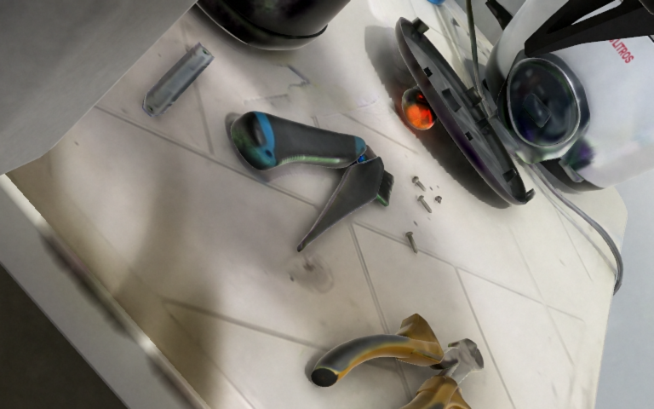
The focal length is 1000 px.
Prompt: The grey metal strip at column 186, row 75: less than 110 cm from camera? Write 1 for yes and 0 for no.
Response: 1

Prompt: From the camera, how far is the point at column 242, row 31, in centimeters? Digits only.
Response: 68.5

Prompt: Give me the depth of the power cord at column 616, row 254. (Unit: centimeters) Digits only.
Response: 98.5

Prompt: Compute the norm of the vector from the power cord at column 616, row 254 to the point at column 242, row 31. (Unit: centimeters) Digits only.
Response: 48.7

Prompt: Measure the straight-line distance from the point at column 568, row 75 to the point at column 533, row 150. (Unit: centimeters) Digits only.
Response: 8.5

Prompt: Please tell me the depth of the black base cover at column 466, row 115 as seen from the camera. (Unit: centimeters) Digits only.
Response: 94.0

